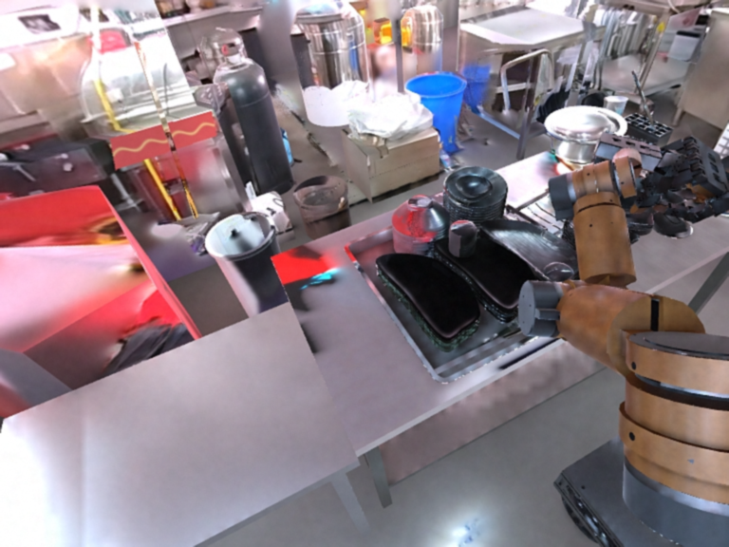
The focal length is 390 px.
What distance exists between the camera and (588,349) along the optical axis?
527mm

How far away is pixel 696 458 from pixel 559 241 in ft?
2.767

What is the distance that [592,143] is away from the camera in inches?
56.21

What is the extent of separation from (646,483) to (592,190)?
0.534 m

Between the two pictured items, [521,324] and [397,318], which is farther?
[397,318]

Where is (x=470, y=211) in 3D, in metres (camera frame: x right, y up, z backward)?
(0.316, 0.186, -1.175)

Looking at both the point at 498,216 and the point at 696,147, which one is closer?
the point at 696,147

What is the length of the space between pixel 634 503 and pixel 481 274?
28.01 inches

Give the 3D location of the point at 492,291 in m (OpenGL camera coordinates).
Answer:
(0.332, -0.046, -1.024)

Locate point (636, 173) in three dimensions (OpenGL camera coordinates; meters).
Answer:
(0.532, 0.196, -0.770)

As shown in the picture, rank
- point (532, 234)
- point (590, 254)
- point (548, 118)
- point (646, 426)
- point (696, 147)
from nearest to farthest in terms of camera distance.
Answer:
point (646, 426), point (590, 254), point (696, 147), point (532, 234), point (548, 118)

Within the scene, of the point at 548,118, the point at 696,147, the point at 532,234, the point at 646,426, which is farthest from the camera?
the point at 548,118

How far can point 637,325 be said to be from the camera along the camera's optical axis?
457mm

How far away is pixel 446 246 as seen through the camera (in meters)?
1.155

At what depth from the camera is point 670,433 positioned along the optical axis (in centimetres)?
35.8

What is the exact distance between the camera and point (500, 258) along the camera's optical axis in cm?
109.8

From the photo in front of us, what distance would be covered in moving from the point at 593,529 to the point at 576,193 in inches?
38.60

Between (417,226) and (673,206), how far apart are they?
64.0 cm

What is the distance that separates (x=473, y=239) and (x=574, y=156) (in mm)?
758

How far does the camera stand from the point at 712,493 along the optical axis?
340mm

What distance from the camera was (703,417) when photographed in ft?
1.116

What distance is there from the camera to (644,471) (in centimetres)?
38.1
